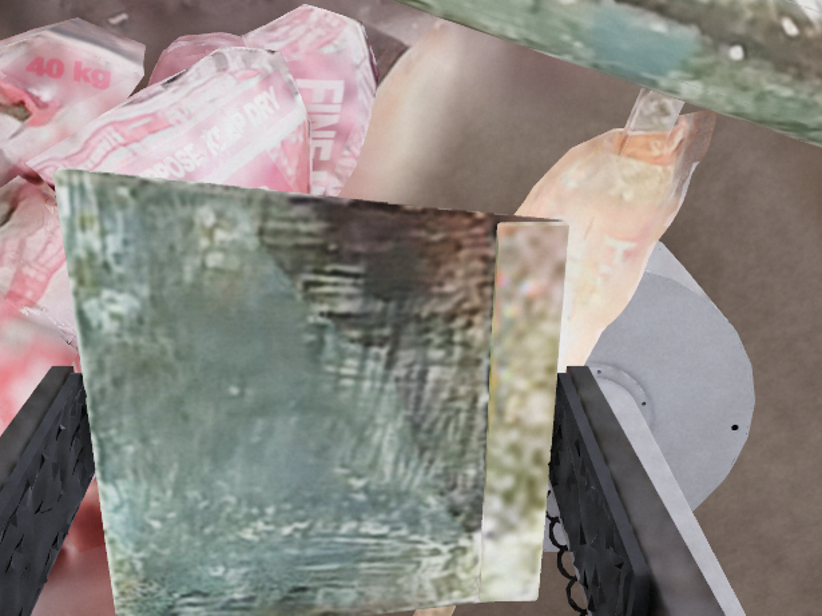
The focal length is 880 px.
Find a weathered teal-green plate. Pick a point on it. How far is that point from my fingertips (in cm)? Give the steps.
Where the fingertips would meet: at (321, 421), depth ≈ 16.7 cm
Weathered teal-green plate: at (290, 464), depth ≈ 16.8 cm
Ahead = object depth − fingertip depth = 16.8 − 16.7 = 0.1 cm
Right of the fingertips ≈ -0.6 cm
Down from the fingertips ≈ 0.8 cm
Total distance = √(ahead² + right² + down²) = √(0.1² + (-0.6)² + 0.8²) = 1.0 cm
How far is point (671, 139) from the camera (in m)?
0.67
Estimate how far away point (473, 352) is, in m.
0.16
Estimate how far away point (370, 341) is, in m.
0.16
